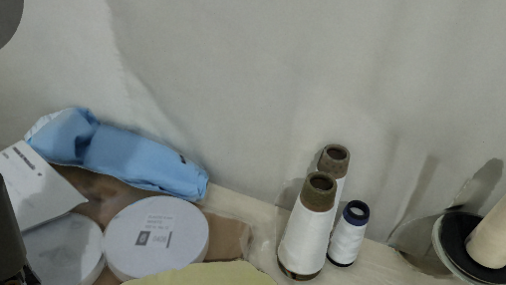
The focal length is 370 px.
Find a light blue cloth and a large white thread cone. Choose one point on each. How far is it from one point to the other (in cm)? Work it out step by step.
Light blue cloth: pixel (67, 141), depth ~ 64.5 cm
Large white thread cone: pixel (308, 261), depth ~ 52.9 cm
Offset in the image plane ~ 45.0 cm
Depth offset = 64.5 - 52.9 = 11.6 cm
Distance = sqrt(offset in the image plane**2 + depth offset**2) = sqrt(45.0**2 + 11.6**2) = 46.5 cm
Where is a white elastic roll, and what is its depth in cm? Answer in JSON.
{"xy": [173, 228], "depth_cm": 55.9}
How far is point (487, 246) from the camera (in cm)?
44.3
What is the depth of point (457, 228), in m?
0.504
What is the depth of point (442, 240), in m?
0.486
